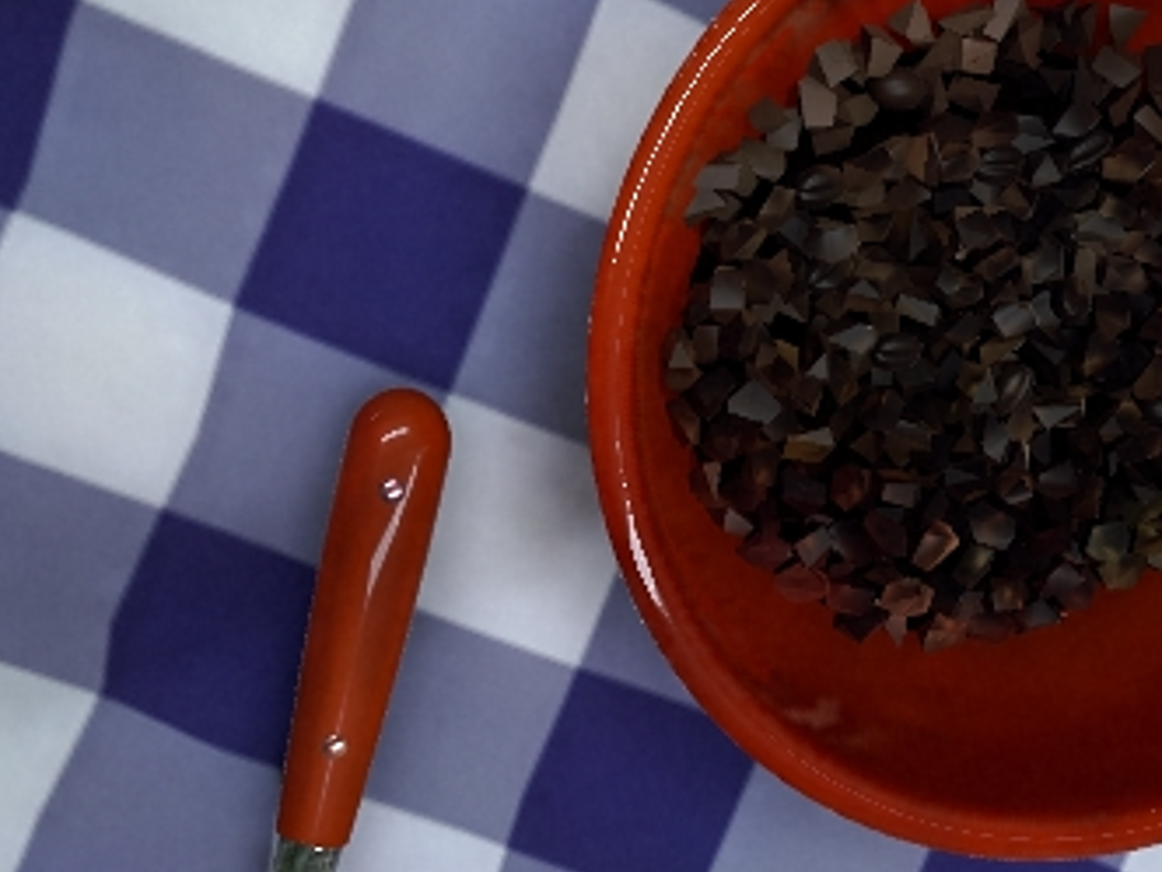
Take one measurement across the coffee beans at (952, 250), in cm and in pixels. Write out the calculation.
True size ≈ 11.7 cm
Edges: (883, 21), (1063, 618)
Size in pixels = sqrt((1063 - 883)^2 + (618 - 21)^2) = 624 px
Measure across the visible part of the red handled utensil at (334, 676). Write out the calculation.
True size ≈ 1.7 cm
Edges: (301, 669), (391, 689)
Size in pixels = sqrt((391 - 301)^2 + (689 - 669)^2) = 92 px
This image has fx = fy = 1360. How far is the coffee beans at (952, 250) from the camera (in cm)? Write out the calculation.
Depth = focal length * true size / size in pixels = 1360 * 11.7 / 624 = 25.5 cm
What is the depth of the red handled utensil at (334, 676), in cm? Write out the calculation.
Depth = focal length * true size / size in pixels = 1360 * 1.7 / 92 = 25.1 cm
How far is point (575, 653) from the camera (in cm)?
27.0
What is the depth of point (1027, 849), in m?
0.23
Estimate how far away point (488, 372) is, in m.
0.26
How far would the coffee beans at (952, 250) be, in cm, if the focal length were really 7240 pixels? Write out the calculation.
Depth = focal length * true size / size in pixels = 7240 * 11.7 / 624 = 135.8 cm
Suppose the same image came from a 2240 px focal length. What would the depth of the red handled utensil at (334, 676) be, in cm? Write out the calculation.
Depth = focal length * true size / size in pixels = 2240 * 1.7 / 92 = 41.4 cm
